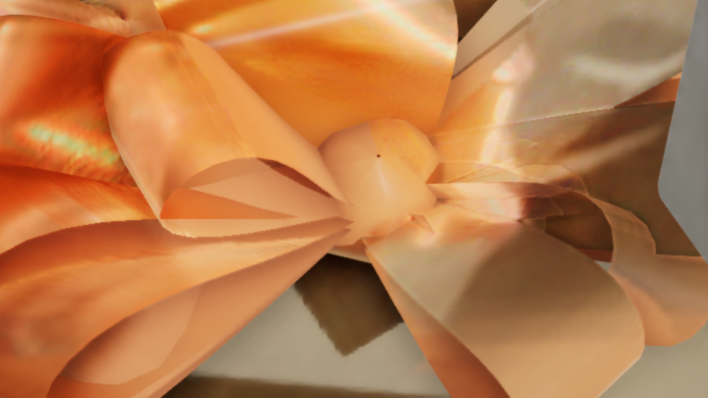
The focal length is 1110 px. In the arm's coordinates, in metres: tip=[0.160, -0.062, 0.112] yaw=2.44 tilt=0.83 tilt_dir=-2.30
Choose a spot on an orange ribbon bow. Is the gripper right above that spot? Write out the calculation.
Orange ribbon bow: pixel (54, 293)
Spot straight below the gripper: (197, 327)
Gap right in the image ≈ -0.019 m
Gap up in the image ≈ 0.001 m
Image right, in the arm's axes = (cos(yaw), sin(yaw)) = (cos(2.44), sin(2.44)) = (-0.764, 0.645)
Image up, in the arm's axes = (-sin(yaw), cos(yaw)) = (-0.645, -0.764)
Move = gap right × image right + gap up × image up = -0.019 × (-0.764, 0.645) + 0.001 × (-0.645, -0.764) = (0.014, -0.013) m
Goal = tip + move = (0.160, -0.062) + (0.014, -0.013) = (0.174, -0.075) m
Distance to move = √(0.014² + (-0.013)²) = 0.019 m
Lined up (within 0.02 m)? 0.019 < 0.02, so yes
